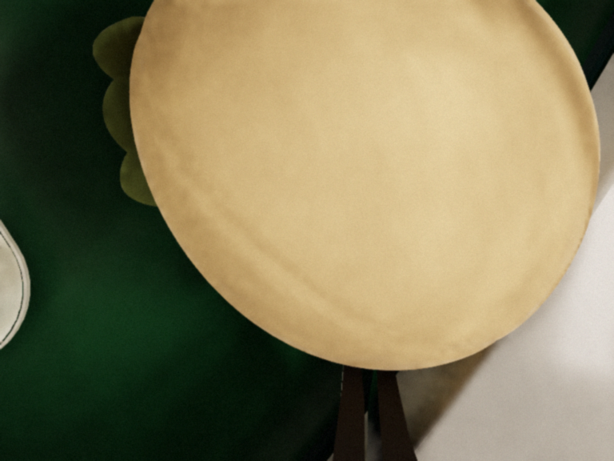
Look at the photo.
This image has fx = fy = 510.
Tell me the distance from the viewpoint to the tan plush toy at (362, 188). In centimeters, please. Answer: Around 6.6cm.
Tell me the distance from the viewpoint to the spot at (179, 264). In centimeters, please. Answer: Close to 14.2cm.
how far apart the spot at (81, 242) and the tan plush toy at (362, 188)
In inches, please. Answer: About 4.0in.
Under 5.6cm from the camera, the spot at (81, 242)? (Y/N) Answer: N
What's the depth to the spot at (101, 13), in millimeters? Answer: About 137mm from the camera.
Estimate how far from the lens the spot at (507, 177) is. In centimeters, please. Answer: Its depth is about 6.8cm.
